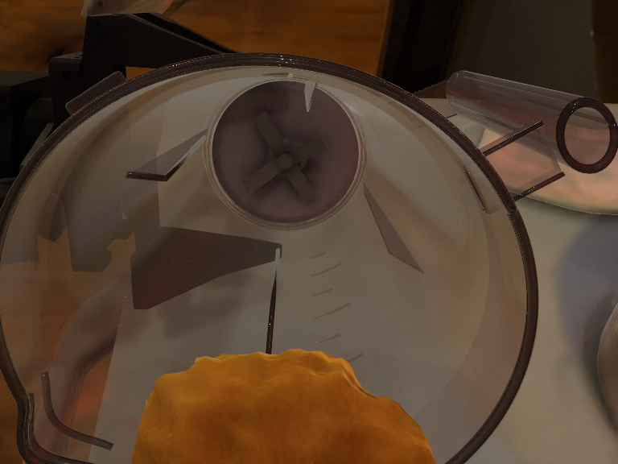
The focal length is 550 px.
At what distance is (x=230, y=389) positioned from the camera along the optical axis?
0.090 m

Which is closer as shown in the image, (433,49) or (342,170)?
(342,170)

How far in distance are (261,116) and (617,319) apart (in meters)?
0.238

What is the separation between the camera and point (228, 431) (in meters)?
0.088

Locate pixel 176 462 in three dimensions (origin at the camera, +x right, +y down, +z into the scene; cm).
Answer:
(-2.1, 3.7, 8.8)

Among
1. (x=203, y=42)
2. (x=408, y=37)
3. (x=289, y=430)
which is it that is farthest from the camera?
(x=408, y=37)

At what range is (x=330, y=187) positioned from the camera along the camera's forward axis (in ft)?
1.021

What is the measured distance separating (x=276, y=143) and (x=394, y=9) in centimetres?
126.7

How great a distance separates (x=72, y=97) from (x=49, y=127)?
16 millimetres

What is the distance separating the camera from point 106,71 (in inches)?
9.26

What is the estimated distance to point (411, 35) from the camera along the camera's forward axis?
1.472m

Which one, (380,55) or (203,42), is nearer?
(203,42)

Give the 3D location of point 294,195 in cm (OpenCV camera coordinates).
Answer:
(-0.8, -2.1, 31.2)

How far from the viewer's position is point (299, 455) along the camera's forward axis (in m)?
0.088

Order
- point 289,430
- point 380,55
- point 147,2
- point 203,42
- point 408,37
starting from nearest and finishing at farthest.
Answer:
point 289,430 → point 203,42 → point 408,37 → point 380,55 → point 147,2

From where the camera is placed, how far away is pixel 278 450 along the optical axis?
88 millimetres

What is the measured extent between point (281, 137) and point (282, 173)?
1.9 centimetres

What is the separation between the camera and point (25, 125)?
0.839 ft

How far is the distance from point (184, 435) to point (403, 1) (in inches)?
57.71

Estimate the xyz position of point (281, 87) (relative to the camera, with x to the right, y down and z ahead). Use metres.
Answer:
(-0.015, -0.076, 0.291)

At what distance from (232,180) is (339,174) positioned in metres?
0.059

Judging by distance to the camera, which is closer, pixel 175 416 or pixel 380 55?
pixel 175 416

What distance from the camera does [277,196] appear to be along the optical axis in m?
0.313
